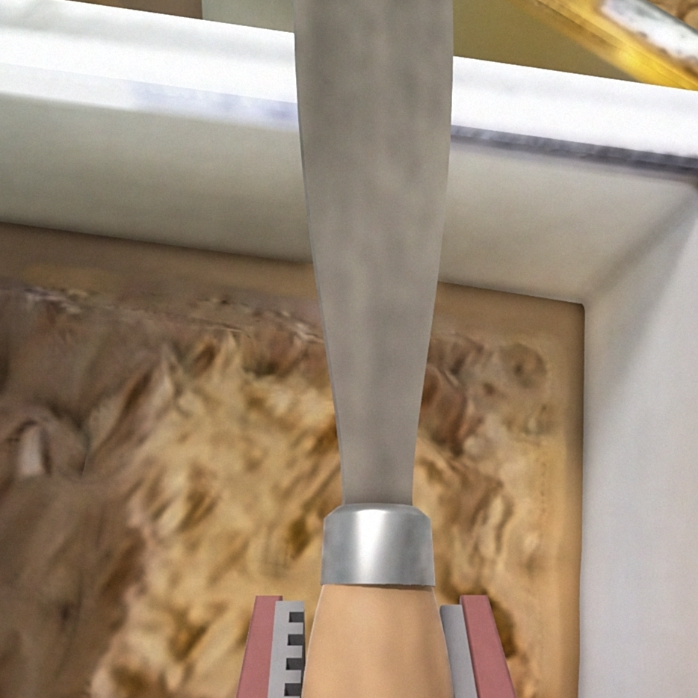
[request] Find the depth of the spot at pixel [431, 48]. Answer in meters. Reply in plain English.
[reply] The estimated depth of the spot at pixel [431, 48] from the camera is 0.141 m.
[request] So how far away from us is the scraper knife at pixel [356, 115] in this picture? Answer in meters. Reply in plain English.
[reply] In camera coordinates, the scraper knife at pixel [356, 115] has a depth of 0.131 m.
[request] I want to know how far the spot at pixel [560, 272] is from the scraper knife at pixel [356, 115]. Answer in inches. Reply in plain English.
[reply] The direct distance between the spot at pixel [560, 272] and the scraper knife at pixel [356, 115] works out to 5.5 in.
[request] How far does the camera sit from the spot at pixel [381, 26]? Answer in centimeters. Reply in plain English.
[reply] Looking through the camera, the spot at pixel [381, 26] is about 13.8 cm away.
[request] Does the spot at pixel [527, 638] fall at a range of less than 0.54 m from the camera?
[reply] Yes.
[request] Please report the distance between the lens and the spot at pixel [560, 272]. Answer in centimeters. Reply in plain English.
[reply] The spot at pixel [560, 272] appears at a camera distance of 25.7 cm.
